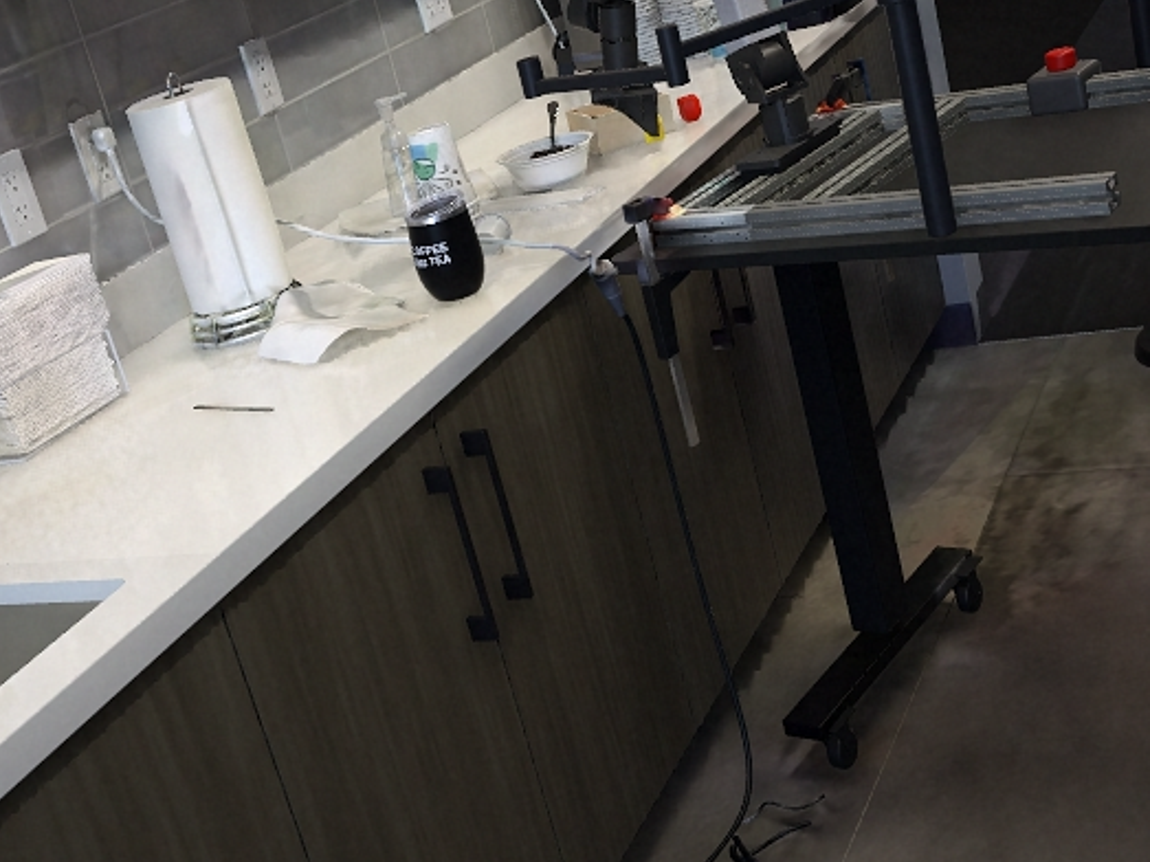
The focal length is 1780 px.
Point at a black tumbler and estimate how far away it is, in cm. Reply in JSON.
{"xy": [460, 253], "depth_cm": 221.7}
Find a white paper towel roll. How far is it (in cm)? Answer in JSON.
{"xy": [201, 124], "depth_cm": 226.7}
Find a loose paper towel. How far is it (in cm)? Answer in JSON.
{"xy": [293, 326], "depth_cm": 223.8}
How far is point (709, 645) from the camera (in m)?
2.685
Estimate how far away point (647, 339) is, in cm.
257.1
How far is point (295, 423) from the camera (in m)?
1.959
